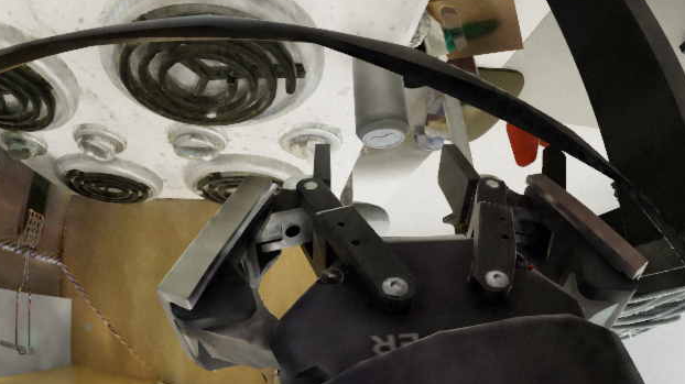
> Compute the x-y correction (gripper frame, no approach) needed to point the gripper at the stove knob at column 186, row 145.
Go 0.14 m to the left and 0.04 m down.
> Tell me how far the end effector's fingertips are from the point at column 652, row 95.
I estimate 0.20 m.
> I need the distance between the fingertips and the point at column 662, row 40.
I estimate 0.25 m.
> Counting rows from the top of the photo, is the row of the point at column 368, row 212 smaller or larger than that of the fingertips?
The row number is larger for the point at column 368, row 212.
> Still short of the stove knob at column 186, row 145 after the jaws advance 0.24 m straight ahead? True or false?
False
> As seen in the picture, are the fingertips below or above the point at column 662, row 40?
In the picture, the fingertips are below the point at column 662, row 40.
